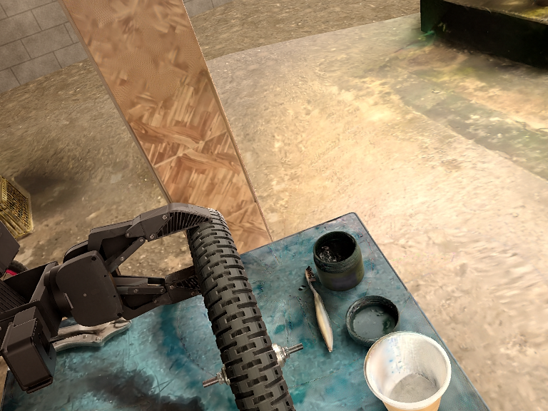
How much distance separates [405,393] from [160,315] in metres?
0.491

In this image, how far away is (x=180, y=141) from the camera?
1.469 m

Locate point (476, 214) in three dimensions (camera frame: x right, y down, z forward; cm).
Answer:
(79.0, 3.5, 189.8)

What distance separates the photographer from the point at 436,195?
2.040 m

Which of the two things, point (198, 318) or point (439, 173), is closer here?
point (198, 318)

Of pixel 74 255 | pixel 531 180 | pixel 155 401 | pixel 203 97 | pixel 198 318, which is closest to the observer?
pixel 74 255

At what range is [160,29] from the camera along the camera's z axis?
1277 millimetres

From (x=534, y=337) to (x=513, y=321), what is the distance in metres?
0.074

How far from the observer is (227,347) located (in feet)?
1.360

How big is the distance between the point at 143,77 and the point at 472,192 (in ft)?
4.555

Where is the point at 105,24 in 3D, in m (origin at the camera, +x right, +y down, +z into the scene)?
(-0.422, -0.452, 1.214)

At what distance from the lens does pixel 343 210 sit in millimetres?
2127

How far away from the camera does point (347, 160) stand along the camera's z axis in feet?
7.858

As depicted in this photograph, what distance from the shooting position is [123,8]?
3.979 ft

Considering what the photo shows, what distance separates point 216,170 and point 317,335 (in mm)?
843

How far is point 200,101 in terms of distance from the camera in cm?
143.0

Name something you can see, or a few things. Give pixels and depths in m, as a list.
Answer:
- plastic tub [417, 369]: 0.745 m
- beige toothbrush [327, 337]: 0.826 m
- dark jar lid [369, 312]: 0.855 m
- dark green jar [346, 257]: 0.917 m

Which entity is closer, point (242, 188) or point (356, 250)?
point (356, 250)
